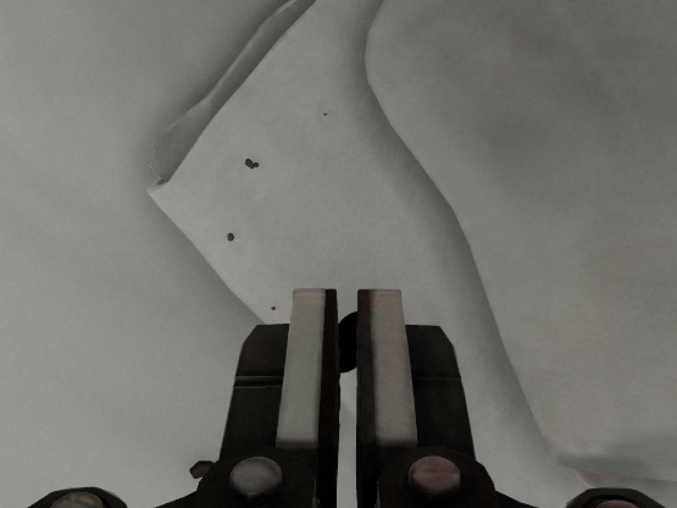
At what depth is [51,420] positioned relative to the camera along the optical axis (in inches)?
10.28

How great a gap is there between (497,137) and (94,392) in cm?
14.1

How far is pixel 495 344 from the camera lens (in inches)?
8.92

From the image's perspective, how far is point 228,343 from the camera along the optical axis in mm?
248

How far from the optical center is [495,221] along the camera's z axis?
188 mm

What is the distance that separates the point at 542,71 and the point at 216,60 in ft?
0.27

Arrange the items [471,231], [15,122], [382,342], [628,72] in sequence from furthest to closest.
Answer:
[15,122] → [471,231] → [628,72] → [382,342]

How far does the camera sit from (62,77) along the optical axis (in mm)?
213

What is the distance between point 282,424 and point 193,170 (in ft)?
0.32

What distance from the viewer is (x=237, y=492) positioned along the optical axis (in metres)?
0.09

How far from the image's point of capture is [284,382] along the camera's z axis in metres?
0.11

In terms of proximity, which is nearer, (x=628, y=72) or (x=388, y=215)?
(x=628, y=72)

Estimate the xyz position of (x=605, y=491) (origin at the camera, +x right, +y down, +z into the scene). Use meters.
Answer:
(0.027, 0.024, 0.094)

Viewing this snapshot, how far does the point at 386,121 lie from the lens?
0.651 feet

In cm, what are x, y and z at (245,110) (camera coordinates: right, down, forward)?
(-1.9, -3.0, 19.1)

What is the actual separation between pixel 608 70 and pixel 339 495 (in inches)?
6.40

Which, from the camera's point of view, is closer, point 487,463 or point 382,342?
point 382,342

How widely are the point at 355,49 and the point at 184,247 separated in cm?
7.3

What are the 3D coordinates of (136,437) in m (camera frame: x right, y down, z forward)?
(-0.058, 0.053, 0.264)

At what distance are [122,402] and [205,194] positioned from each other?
8.8 cm

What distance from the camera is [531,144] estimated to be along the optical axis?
173 millimetres

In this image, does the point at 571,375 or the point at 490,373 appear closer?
the point at 571,375

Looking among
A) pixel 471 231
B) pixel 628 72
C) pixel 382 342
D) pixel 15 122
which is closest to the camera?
pixel 382 342
